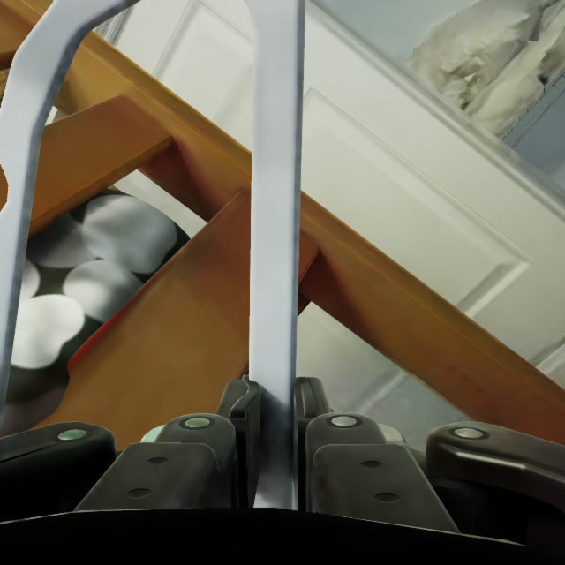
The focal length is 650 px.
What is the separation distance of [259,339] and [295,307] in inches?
0.42

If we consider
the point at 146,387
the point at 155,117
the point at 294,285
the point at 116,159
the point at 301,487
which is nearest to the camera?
the point at 301,487

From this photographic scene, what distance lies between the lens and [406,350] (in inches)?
25.79

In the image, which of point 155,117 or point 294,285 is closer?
point 294,285

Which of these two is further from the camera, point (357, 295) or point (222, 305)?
point (357, 295)

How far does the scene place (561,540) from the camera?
0.090 metres

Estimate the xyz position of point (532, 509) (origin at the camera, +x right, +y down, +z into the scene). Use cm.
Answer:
(3.6, 3.3, 9.4)

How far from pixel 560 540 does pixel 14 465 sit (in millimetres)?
76

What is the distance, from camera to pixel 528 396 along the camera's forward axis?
0.637 meters

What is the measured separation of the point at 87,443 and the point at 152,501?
36 millimetres

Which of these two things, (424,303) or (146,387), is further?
(424,303)

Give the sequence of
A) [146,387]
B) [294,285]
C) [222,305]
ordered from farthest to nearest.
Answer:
[222,305] → [146,387] → [294,285]

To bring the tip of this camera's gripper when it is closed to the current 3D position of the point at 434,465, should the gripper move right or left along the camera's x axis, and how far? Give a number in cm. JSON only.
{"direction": "right", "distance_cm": 2.4}

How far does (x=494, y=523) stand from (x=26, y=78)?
12.7cm

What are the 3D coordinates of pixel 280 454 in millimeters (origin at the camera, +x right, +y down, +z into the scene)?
(0, 38, 143)

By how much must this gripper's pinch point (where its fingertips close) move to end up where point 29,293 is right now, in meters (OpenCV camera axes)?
(-0.160, -0.025, 0.266)

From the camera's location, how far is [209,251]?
1.735 feet

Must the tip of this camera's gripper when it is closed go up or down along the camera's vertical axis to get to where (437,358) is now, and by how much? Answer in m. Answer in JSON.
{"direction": "down", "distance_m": 0.044}

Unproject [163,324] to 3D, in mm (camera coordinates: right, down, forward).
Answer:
(-81, 29, 443)

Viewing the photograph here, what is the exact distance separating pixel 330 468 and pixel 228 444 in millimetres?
27

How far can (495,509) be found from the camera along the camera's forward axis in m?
0.094

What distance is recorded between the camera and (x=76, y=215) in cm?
49.0

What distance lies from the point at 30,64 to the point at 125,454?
0.101m

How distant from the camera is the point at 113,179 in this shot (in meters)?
0.540

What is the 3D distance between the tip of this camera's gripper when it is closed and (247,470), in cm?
3.5

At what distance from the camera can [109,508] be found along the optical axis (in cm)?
6.1

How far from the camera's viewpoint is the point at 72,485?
0.305ft
